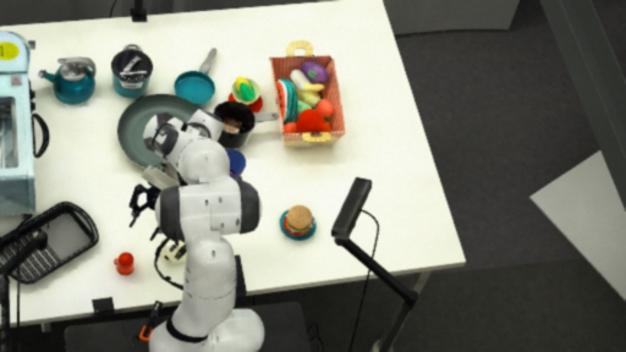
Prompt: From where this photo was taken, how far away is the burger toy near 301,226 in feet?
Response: 10.9 feet

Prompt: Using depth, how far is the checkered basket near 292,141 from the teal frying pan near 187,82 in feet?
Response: 1.2 feet

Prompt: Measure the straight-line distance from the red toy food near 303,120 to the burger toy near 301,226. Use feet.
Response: 1.0 feet

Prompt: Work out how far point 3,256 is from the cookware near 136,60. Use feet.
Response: 2.2 feet

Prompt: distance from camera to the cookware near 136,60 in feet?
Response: 11.3 feet

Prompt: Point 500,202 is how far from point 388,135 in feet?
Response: 3.3 feet

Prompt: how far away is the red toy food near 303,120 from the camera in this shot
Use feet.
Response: 11.3 feet

